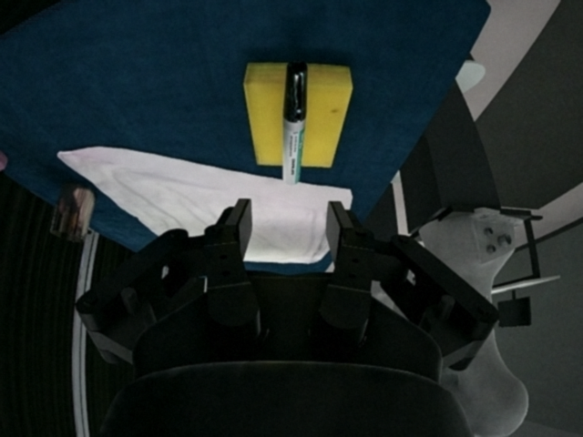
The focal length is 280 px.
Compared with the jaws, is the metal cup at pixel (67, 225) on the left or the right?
Left
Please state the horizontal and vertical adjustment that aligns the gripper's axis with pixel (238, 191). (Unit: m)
0.068m to the left, then 0.050m down
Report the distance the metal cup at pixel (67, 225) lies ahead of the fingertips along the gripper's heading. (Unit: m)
0.129m
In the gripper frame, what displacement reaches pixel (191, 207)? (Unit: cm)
15.1cm to the left, then 8.7cm down, then 23.1cm forward
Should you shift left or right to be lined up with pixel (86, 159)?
Left
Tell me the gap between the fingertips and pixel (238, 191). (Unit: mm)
210mm
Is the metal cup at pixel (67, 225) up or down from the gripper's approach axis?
Down
